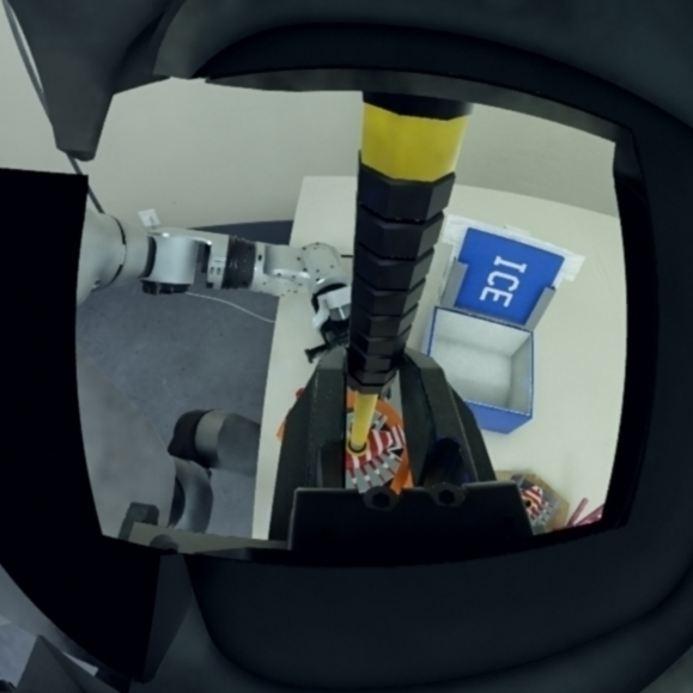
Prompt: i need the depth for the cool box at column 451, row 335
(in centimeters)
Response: 44.8cm

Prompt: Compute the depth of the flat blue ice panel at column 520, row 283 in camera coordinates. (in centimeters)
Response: 35.0cm

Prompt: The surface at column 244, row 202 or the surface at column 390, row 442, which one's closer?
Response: the surface at column 390, row 442

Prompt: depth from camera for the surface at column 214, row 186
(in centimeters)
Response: 120.9cm

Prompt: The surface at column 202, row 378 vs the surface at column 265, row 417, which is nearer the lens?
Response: the surface at column 265, row 417

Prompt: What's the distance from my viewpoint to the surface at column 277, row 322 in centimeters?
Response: 47.9cm

